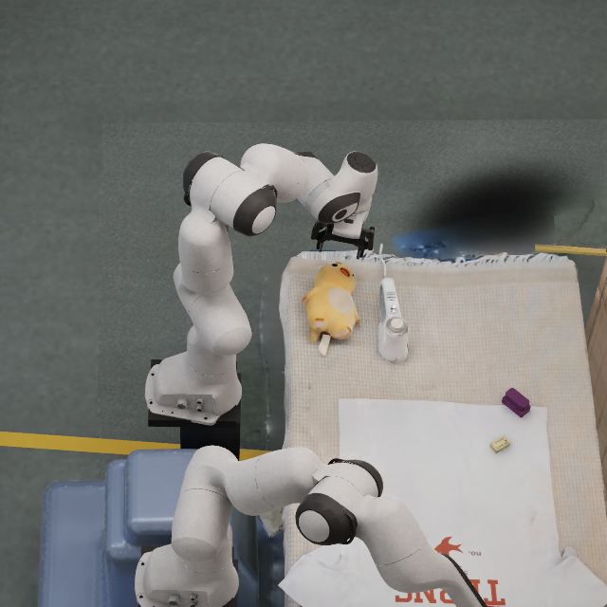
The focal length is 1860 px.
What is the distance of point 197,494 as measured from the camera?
372.7 cm

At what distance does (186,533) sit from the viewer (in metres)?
3.683

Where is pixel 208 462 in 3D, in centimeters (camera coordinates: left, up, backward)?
(19.2, -32.0, -375.9)

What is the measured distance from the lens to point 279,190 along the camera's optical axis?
3899 millimetres

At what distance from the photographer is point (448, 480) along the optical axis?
4.246 m

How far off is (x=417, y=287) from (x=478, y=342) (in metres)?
0.215

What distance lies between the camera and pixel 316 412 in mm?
4347

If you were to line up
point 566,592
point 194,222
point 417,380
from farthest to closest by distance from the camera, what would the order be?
point 417,380 → point 566,592 → point 194,222

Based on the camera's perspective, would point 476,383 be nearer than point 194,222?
No

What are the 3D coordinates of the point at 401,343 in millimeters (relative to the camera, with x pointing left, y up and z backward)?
(-232, -95, -4398)

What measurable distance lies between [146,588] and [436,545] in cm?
65.4

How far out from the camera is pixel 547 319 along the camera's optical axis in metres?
4.539

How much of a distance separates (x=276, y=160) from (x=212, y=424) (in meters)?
0.734

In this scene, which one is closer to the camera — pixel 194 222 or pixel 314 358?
pixel 194 222

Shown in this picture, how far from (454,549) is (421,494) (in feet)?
0.512

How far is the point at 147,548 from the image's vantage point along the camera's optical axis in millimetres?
4081

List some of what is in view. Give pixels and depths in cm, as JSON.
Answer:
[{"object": "purple block", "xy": [524, 407], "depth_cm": 433.2}, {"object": "white handheld steamer", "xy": [393, 343], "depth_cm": 439.8}, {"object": "yellow plush toy", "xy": [333, 288], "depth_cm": 446.6}]

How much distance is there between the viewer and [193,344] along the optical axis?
13.512ft
